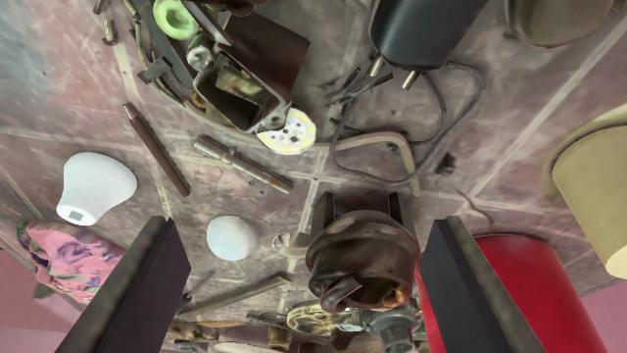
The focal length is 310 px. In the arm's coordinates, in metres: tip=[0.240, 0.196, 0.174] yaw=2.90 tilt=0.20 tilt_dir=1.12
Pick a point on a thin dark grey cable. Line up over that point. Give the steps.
Thin dark grey cable: pixel (353, 105)
Going straight down, the gripper lands at: (319, 36)
Gap right in the picture ≈ 0.024 m
Gap up in the picture ≈ -0.042 m
Picture right, in the arm's axes = (cos(yaw), sin(yaw)) = (cos(2.90), sin(2.90)) = (-0.971, 0.239)
Picture up, in the arm's axes = (-sin(yaw), cos(yaw)) = (-0.239, -0.971)
Move = gap right · picture right + gap up · picture up = 0.024 · (-0.971, 0.239) + (-0.042) · (-0.239, -0.971) = (-0.013, 0.047) m
Goal = tip + move = (0.240, 0.196) + (-0.013, 0.047) = (0.227, 0.243) m
Distance to move = √((-0.013)² + 0.047²) = 0.049 m
Lined up already (within 0.02 m)? 0.049 ≥ 0.02, so no
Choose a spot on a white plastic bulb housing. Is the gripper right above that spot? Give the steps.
White plastic bulb housing: pixel (82, 182)
Going straight down, the gripper lands at: (319, 36)
Gap right in the picture ≈ -0.193 m
Gap up in the picture ≈ -0.111 m
Picture right, in the arm's axes = (cos(yaw), sin(yaw)) = (cos(2.90), sin(2.90)) = (-0.971, 0.239)
Picture up, in the arm's axes = (-sin(yaw), cos(yaw)) = (-0.239, -0.971)
Move = gap right · picture right + gap up · picture up = -0.193 · (-0.971, 0.239) + (-0.111) · (-0.239, -0.971) = (0.214, 0.062) m
Goal = tip + move = (0.240, 0.196) + (0.214, 0.062) = (0.454, 0.258) m
Distance to move = √(0.214² + 0.062²) = 0.223 m
Lined up (within 0.02 m)? 0.223 ≥ 0.02, so no
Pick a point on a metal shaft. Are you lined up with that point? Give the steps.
Metal shaft: pixel (240, 166)
Going straight down, the gripper lands at: (319, 36)
Gap right in the picture ≈ -0.064 m
Gap up in the picture ≈ -0.103 m
Picture right, in the arm's axes = (cos(yaw), sin(yaw)) = (cos(2.90), sin(2.90)) = (-0.971, 0.239)
Picture up, in the arm's axes = (-sin(yaw), cos(yaw)) = (-0.239, -0.971)
Move = gap right · picture right + gap up · picture up = -0.064 · (-0.971, 0.239) + (-0.103) · (-0.239, -0.971) = (0.087, 0.085) m
Goal = tip + move = (0.240, 0.196) + (0.087, 0.085) = (0.327, 0.281) m
Distance to move = √(0.087² + 0.085²) = 0.122 m
Lined up (within 0.02 m)? 0.122 ≥ 0.02, so no
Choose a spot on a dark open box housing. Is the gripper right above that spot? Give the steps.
Dark open box housing: pixel (241, 61)
Going straight down, the gripper lands at: (319, 36)
Gap right in the picture ≈ -0.036 m
Gap up in the picture ≈ 0.009 m (measured in the arm's xy plane; from this camera angle, the point appears below the landing spot)
Picture right, in the arm's axes = (cos(yaw), sin(yaw)) = (cos(2.90), sin(2.90)) = (-0.971, 0.239)
Picture up, in the arm's axes = (-sin(yaw), cos(yaw)) = (-0.239, -0.971)
Move = gap right · picture right + gap up · picture up = -0.036 · (-0.971, 0.239) + 0.009 · (-0.239, -0.971) = (0.033, -0.017) m
Goal = tip + move = (0.240, 0.196) + (0.033, -0.017) = (0.273, 0.179) m
Distance to move = √(0.033² + (-0.017)²) = 0.037 m
Lined up (within 0.02 m)? 0.037 ≥ 0.02, so no
